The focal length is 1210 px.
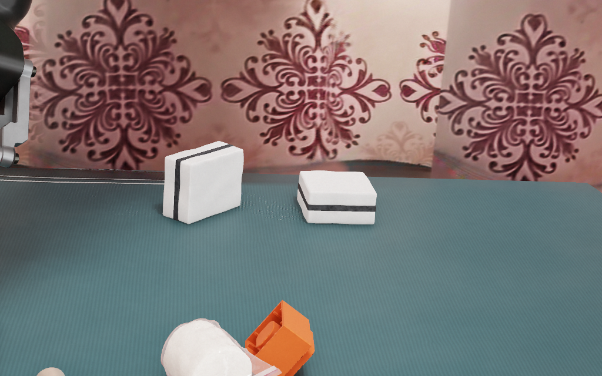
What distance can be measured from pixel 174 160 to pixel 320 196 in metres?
0.108

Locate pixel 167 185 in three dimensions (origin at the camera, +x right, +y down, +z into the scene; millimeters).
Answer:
(-95, -1, 862)

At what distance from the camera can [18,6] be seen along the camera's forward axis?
57.3 cm

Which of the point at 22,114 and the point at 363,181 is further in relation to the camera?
the point at 363,181

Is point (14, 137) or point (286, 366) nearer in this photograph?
point (14, 137)

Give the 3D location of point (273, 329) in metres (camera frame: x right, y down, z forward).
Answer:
(-0.014, 0.075, 0.638)

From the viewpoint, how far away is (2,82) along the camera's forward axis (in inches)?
21.96

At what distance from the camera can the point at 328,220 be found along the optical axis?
2.884ft

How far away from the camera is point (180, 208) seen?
858mm

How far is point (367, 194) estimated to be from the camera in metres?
0.877

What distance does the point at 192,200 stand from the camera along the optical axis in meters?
0.853

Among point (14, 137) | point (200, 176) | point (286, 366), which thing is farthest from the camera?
point (200, 176)

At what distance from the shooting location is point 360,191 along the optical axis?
0.879 m

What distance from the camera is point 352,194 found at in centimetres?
87.5

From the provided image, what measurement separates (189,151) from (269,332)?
0.260 m

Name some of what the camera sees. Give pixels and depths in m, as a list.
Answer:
- white sponge (196, 177): 0.850 m

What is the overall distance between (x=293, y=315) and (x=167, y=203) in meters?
0.242

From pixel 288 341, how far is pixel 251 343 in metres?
0.039
